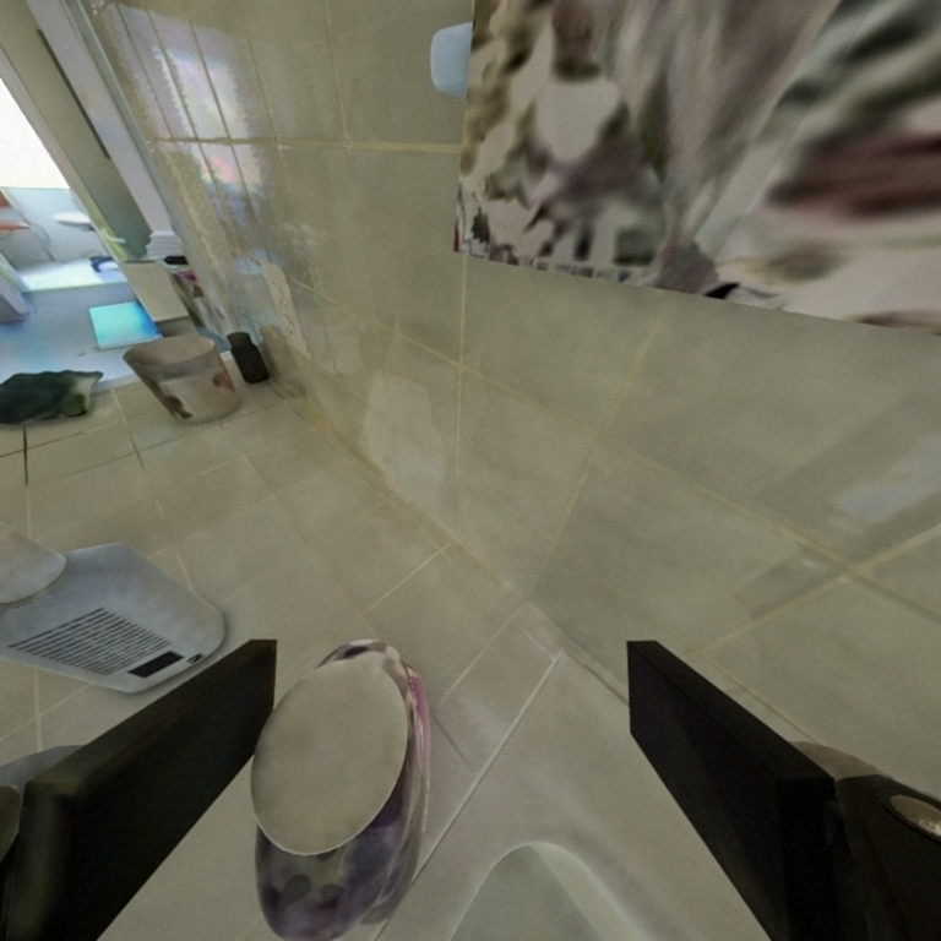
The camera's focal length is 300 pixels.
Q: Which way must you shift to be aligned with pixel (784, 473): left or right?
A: Right, no doubt.
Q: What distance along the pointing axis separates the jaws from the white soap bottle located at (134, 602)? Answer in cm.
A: Something like 12.5 cm.
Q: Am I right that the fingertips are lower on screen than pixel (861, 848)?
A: No.
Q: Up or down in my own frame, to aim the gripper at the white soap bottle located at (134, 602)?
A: It's down in the gripper's frame.
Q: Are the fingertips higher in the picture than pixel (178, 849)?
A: Yes.
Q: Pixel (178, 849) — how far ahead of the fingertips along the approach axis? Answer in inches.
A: 5.3 in more.
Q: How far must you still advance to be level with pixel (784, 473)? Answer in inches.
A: Pixel (784, 473) is 1.2 in ahead.
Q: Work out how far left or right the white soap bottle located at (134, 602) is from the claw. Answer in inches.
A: 9.0 in left, more or less.
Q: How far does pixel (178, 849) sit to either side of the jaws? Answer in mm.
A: Estimate: 191 mm left.
